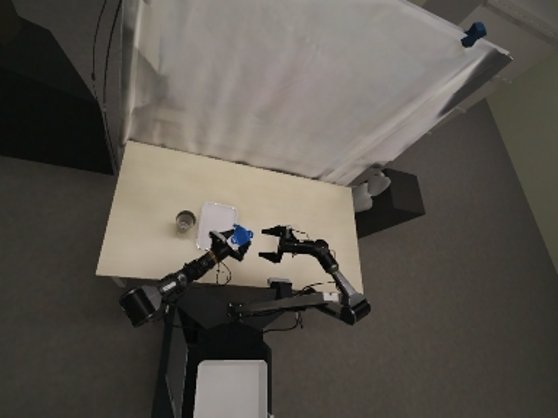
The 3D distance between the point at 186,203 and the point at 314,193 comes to 0.8 m.
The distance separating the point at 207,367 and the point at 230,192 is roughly 0.8 m.
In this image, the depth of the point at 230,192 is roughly 1.4 m.
